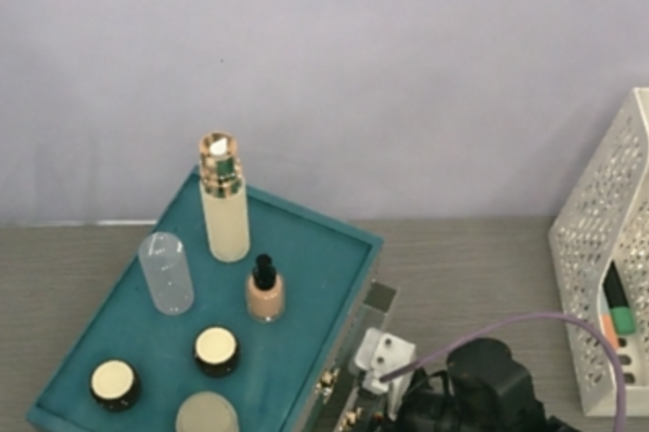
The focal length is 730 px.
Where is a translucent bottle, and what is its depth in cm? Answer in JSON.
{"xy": [165, 272], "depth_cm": 65.7}
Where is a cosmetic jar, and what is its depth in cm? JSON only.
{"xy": [222, 348], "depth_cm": 68.8}
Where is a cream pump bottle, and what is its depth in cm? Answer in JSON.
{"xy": [228, 203], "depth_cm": 67.5}
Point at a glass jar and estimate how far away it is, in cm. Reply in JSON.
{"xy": [218, 424], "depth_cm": 63.7}
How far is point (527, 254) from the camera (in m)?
0.98
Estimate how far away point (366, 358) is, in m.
0.66
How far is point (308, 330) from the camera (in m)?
0.73
